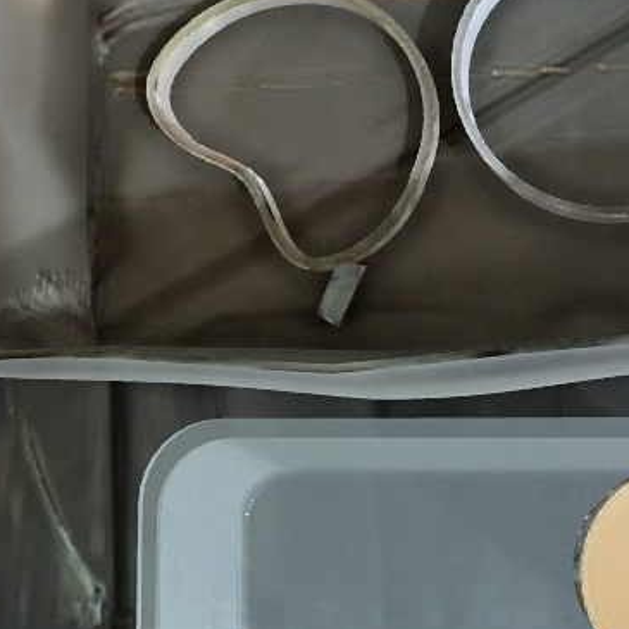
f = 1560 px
### Find which of the point at (597, 342) and the loop band located at (333, 304) lies farther from the camera.
The loop band located at (333, 304).

### What depth would a depth sensor at the camera report for the point at (622, 321)? Report lengths in metres. A rough figure will do.
Approx. 0.44 m.

### Say the depth of the point at (240, 348). Report lengths in metres. A rough figure will do.
Approx. 0.46 m.

